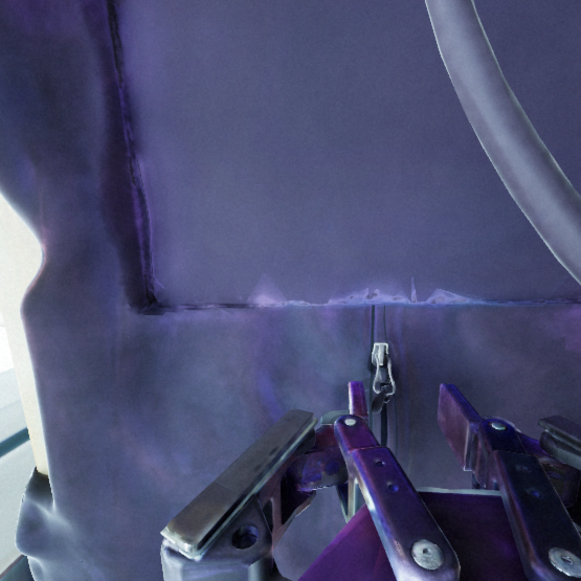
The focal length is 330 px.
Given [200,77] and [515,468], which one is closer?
[515,468]

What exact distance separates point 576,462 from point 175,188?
0.697ft

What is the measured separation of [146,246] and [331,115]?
125mm

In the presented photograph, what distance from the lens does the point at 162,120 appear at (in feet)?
0.626

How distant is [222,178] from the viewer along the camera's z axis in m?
0.189

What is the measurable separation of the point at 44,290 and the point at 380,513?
0.186m

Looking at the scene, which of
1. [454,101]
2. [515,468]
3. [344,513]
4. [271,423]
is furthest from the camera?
[271,423]

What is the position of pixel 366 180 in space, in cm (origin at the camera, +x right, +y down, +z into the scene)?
(4.2, -5.7, 17.7)

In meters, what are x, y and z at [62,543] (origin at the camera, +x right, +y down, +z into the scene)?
(-0.156, 0.176, 0.225)

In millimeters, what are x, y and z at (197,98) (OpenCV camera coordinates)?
(-47, -99, 186)

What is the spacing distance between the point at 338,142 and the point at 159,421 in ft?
0.627

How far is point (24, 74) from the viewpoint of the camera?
170 millimetres

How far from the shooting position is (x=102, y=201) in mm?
179

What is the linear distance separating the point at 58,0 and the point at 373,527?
24.3 cm

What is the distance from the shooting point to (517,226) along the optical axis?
167 millimetres

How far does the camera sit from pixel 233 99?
183 mm

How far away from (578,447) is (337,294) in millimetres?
123

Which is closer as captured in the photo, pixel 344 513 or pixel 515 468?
pixel 515 468

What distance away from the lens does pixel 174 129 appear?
19.0 centimetres

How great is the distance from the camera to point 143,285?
7.83 inches

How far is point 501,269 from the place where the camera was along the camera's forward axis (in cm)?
17.0

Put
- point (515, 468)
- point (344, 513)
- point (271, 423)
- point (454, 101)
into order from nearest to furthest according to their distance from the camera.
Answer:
point (515, 468), point (344, 513), point (454, 101), point (271, 423)
